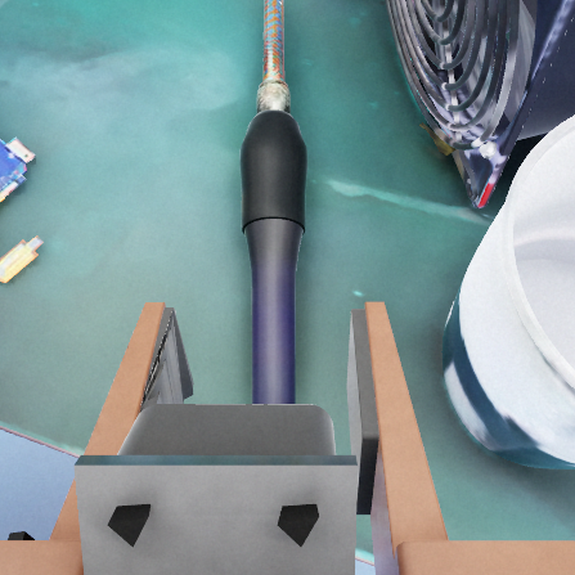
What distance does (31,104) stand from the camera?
26.7 cm

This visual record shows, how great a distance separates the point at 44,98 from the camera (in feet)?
0.879

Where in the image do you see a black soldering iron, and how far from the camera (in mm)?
(283,169), 226 mm

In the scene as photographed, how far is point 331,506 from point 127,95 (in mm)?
234

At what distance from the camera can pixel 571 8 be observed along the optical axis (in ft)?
0.497

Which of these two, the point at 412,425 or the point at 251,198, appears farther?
the point at 251,198

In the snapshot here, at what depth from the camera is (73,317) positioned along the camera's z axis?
23.1cm

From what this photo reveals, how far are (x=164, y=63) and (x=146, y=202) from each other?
0.064 m

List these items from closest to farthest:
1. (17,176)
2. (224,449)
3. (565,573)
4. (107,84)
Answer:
(224,449) → (565,573) → (17,176) → (107,84)

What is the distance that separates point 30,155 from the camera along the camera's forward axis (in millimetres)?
253

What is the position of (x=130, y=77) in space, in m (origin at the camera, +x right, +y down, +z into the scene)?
(-0.062, -0.083, 0.271)

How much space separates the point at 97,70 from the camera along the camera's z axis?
0.273 metres

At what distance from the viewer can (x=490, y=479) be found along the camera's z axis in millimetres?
207

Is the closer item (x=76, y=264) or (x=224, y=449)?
(x=224, y=449)

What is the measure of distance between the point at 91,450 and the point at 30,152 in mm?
168

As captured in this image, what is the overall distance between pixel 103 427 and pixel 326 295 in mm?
121

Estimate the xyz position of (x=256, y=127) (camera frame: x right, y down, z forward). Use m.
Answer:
(-0.011, -0.055, 0.233)

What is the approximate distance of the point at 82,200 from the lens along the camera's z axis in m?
0.249
